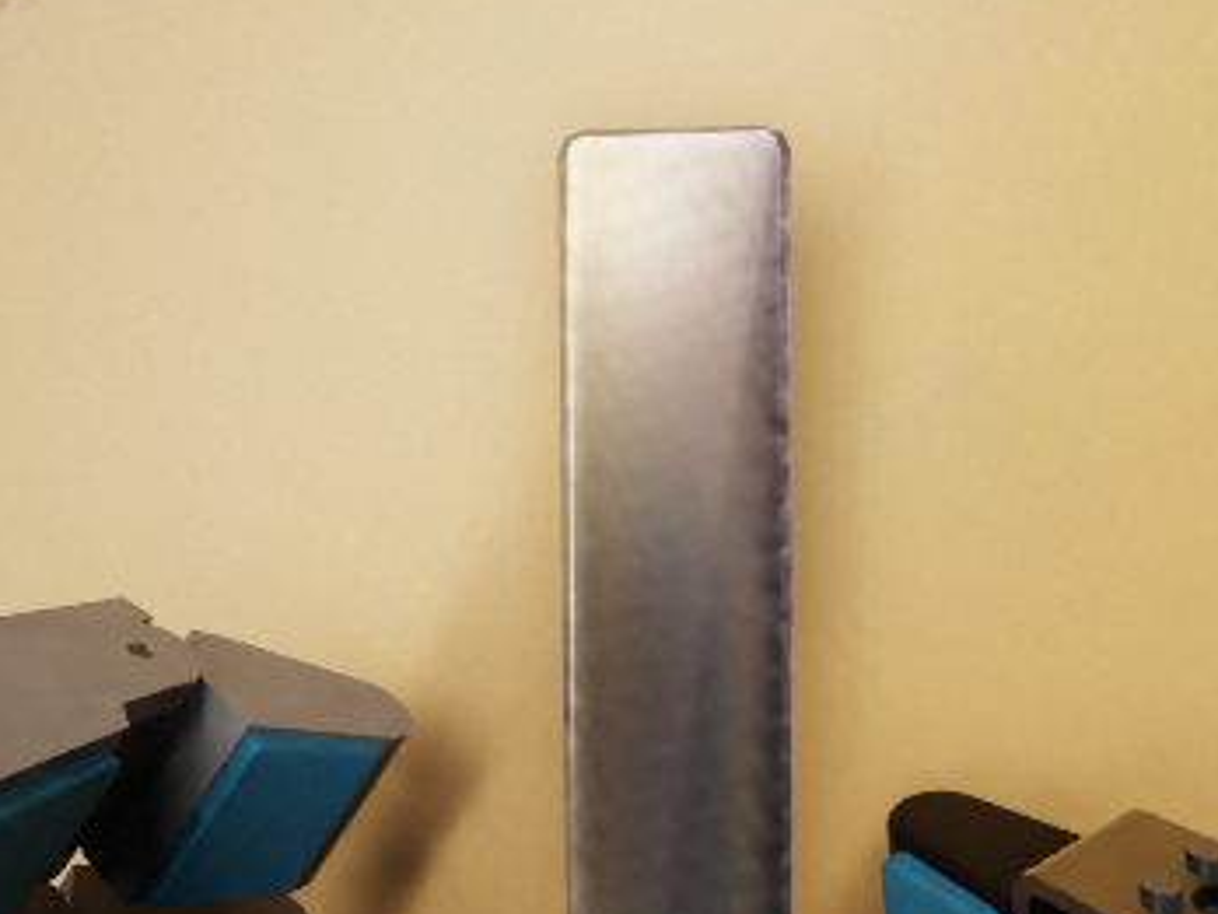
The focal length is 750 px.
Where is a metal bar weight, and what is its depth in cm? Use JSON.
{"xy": [656, 201], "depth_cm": 10.6}
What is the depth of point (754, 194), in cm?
10.6
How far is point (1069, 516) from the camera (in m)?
0.132
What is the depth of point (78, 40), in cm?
13.8
